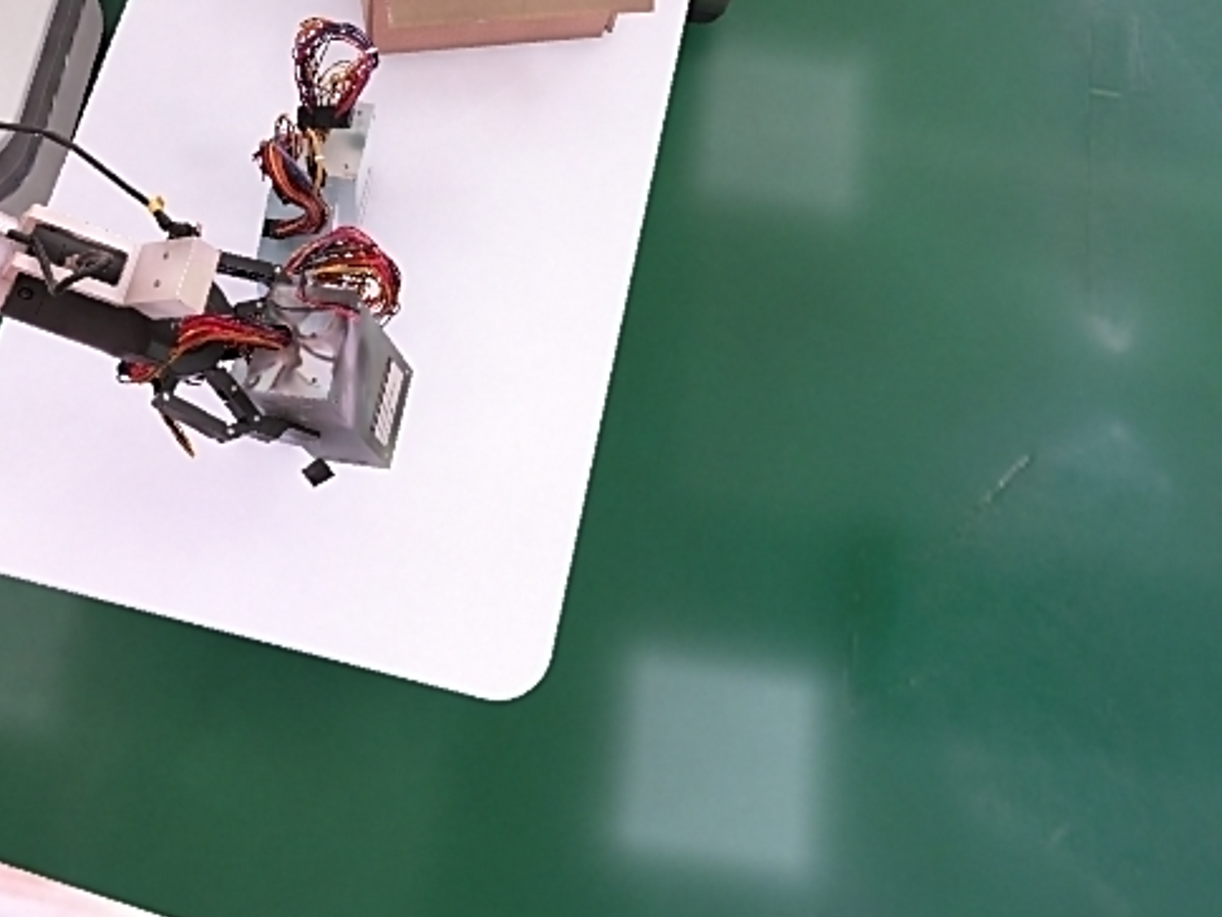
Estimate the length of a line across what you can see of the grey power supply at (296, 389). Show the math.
Actual size ≈ 14.6 cm
Edges: (270, 290), (321, 483)
Apparent size = √((321 - 270)² + (483 - 290)²) = 200 px
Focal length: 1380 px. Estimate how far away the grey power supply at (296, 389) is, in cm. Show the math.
Distance from the camera = focal length · actual size / apparent size = 1380 · 14.6 / 200 = 100.7 cm
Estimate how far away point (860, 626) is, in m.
1.860
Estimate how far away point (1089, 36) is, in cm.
222.8
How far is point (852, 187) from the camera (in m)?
2.103
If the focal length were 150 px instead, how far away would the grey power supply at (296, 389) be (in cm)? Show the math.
Distance from the camera = focal length · actual size / apparent size = 150 · 14.6 / 200 = 10.9 cm
